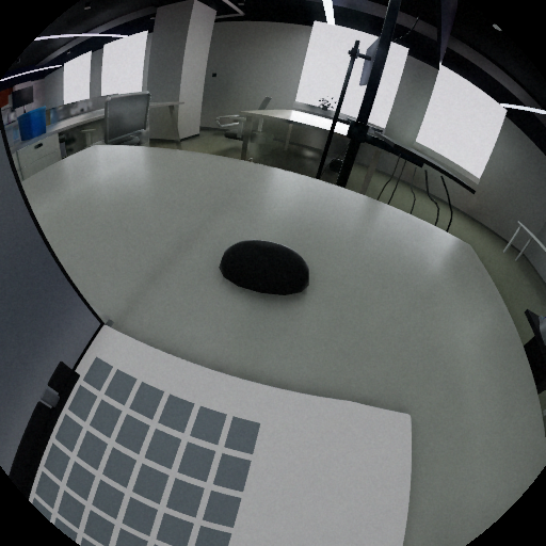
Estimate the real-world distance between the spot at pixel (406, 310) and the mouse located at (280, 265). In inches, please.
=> 6.2 inches
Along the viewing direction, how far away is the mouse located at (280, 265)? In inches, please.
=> 8.1 inches
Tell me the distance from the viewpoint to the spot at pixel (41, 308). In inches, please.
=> 3.4 inches
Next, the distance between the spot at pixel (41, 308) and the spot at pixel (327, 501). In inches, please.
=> 8.1 inches
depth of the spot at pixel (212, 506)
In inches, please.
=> 2.9 inches
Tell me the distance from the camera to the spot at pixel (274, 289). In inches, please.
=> 8.2 inches
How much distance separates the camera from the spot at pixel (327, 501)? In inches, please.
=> 3.3 inches
